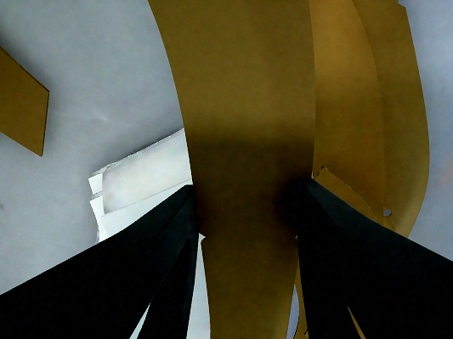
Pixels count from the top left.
After going 0.03 meters forward, am I still short of the tan template at (410, 111)? (yes/no) yes
can u tell if the tan template at (410, 111) is left or right of gripper Right, I think.
